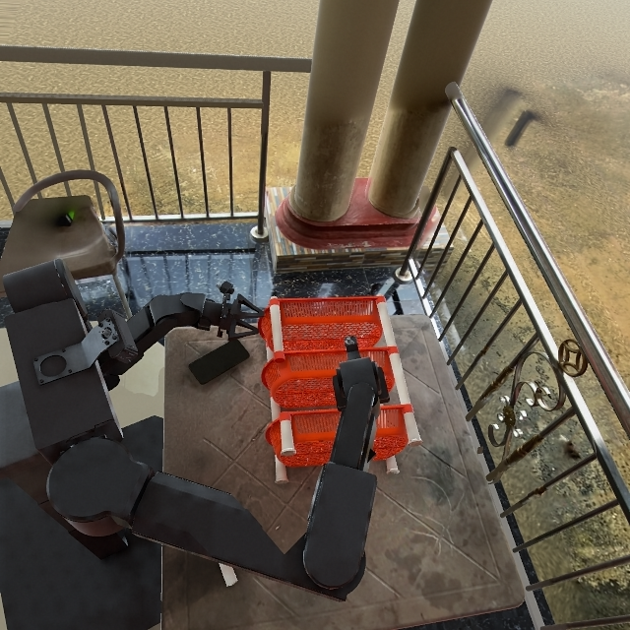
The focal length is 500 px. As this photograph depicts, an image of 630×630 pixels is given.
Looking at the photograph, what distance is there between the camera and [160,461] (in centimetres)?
166.7

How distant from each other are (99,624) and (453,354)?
59.07 inches

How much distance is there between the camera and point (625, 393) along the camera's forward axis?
1194 millimetres

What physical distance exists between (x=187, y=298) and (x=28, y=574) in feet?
3.171

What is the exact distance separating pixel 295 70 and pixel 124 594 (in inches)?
72.68

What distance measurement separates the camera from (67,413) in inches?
30.40

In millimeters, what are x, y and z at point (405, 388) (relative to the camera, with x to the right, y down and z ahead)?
(212, 173, 1186)

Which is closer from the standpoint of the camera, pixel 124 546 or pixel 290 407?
pixel 290 407

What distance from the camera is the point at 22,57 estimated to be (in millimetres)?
1718

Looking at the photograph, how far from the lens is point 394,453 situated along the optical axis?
1.254m

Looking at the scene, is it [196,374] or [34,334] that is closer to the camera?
[34,334]

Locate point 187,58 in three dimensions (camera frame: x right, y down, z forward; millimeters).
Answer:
(-459, -923, 1812)

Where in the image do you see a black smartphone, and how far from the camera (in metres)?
[208,364], 1.398 metres

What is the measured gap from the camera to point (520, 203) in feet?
5.066

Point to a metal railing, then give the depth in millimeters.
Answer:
[552, 355], 1435 millimeters

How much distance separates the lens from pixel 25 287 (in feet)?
2.947

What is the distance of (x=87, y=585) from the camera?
1440 millimetres

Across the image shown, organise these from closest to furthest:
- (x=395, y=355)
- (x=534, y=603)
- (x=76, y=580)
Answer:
(x=395, y=355) < (x=76, y=580) < (x=534, y=603)

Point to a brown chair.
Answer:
[32, 234]

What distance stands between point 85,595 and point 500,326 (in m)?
1.507
